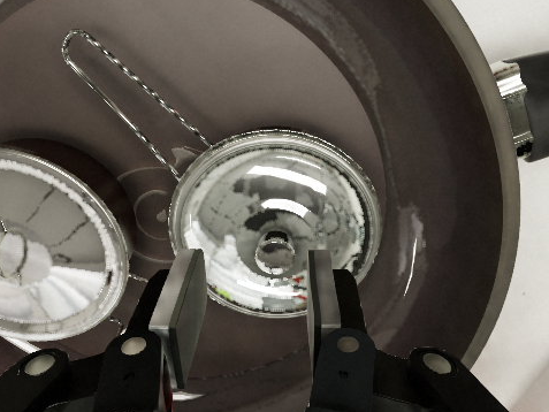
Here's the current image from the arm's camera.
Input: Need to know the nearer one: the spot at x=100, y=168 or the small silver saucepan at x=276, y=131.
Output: The small silver saucepan at x=276, y=131.
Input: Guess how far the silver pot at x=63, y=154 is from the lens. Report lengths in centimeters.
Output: About 21.7 cm.
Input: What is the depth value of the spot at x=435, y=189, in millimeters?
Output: About 222 mm.
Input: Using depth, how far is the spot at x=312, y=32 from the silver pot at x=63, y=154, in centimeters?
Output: About 12.5 cm.
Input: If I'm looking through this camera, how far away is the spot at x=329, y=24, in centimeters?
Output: About 19.9 cm.
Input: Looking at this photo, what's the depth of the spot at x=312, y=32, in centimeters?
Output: About 20.4 cm.
